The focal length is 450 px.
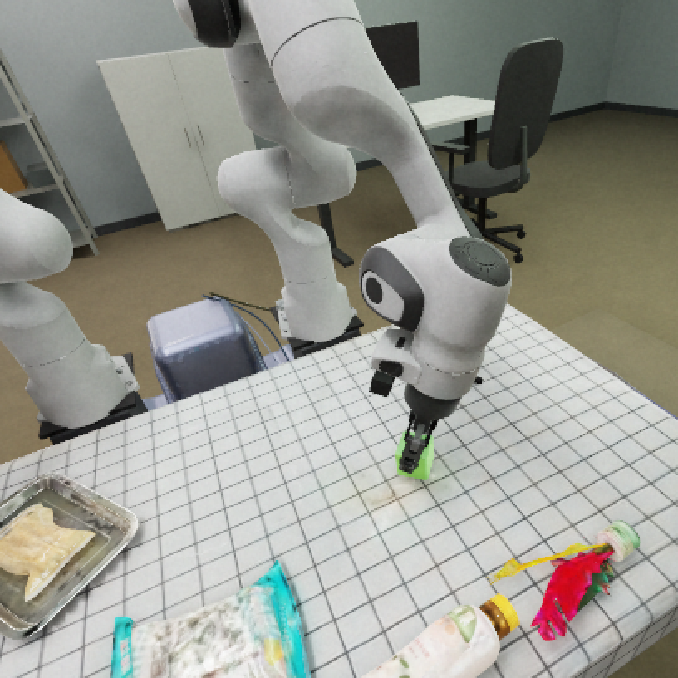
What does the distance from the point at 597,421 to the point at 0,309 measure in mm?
992

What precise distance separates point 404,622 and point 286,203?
70.7 centimetres

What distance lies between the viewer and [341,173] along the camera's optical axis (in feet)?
2.782

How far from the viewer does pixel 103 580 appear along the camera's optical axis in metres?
0.626

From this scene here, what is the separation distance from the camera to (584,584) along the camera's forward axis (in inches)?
18.37

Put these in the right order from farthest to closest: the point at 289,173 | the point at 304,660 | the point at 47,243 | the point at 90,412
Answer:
the point at 90,412, the point at 289,173, the point at 47,243, the point at 304,660

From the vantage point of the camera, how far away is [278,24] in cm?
47.7

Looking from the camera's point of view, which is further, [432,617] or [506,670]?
[432,617]

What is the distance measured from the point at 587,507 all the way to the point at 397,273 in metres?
0.423

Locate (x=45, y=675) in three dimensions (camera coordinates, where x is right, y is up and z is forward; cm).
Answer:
(-33.6, -39.5, 53.8)

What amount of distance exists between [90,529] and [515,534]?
0.619m

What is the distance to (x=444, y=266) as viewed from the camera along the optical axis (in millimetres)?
446

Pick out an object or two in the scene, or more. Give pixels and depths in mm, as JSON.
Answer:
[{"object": "shuttlecock", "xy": [564, 582], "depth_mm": 471}, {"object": "white bottle", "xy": [471, 653], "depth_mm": 415}, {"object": "metal tray", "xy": [2, 597], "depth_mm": 629}]

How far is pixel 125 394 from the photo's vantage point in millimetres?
956

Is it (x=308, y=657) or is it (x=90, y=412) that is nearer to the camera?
(x=308, y=657)

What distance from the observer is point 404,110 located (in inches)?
20.83

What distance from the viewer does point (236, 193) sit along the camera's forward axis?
84.5 cm

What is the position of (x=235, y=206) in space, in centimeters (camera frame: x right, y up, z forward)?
(-18.0, 23.7, 86.5)
